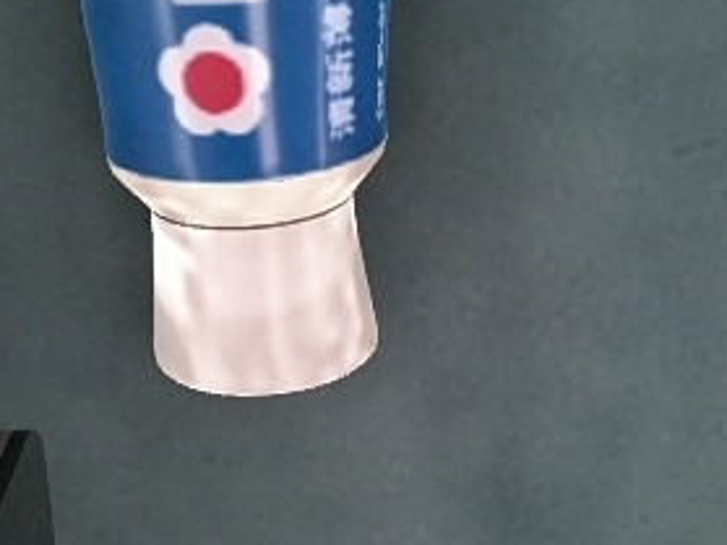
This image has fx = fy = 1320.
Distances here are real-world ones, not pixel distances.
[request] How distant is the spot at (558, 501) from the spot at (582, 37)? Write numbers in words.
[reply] three inches
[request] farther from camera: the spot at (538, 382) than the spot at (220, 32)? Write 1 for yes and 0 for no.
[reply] 1
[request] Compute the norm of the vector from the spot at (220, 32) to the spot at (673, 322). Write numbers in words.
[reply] four inches
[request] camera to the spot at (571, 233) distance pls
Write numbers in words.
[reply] eight inches
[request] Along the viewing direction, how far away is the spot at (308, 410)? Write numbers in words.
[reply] nine inches
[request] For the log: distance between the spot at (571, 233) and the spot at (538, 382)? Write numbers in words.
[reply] one inch
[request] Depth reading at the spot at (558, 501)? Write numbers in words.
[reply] nine inches
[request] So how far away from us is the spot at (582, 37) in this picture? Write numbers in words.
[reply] eight inches
